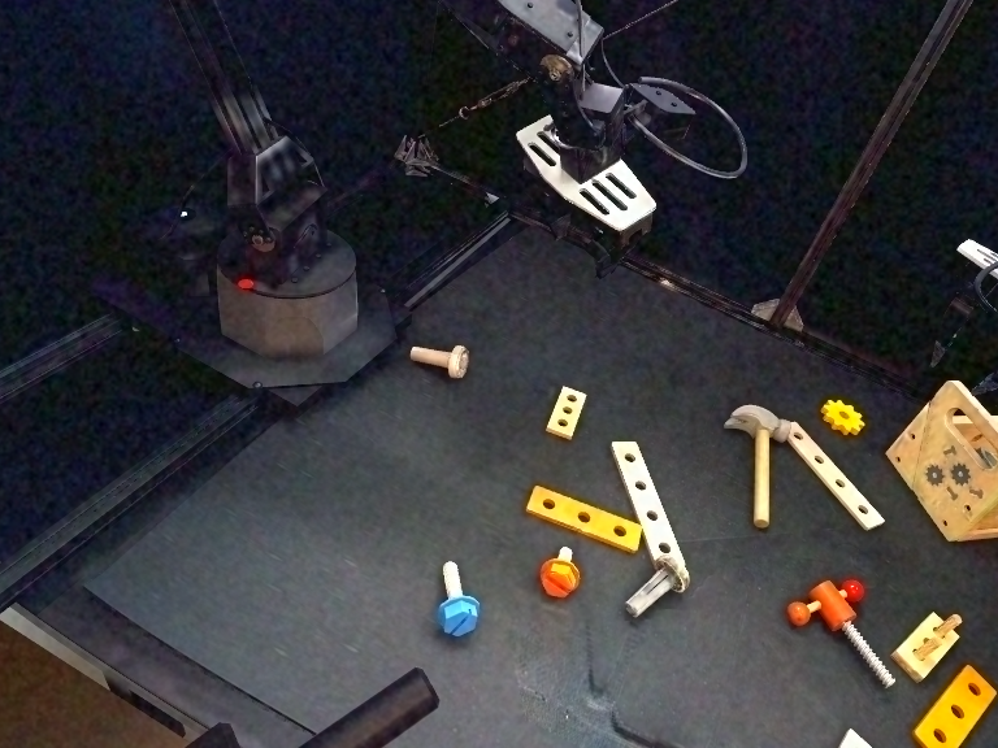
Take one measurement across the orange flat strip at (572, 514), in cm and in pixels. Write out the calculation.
Actual size ~ 10.9 cm
Edges: (530, 498), (639, 540)
Size in the image = sqrt((639 - 530)**2 + (540 - 498)**2) = 117 px
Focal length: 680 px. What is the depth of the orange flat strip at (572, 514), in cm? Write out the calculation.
Depth = focal length * actual size / size in the image = 680 * 10.9 / 117 = 63.4 cm
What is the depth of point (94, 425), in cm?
58.9
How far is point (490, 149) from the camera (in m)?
1.009
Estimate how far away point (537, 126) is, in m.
0.620
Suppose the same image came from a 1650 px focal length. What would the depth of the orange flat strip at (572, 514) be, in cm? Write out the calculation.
Depth = focal length * actual size / size in the image = 1650 * 10.9 / 117 = 153.7 cm
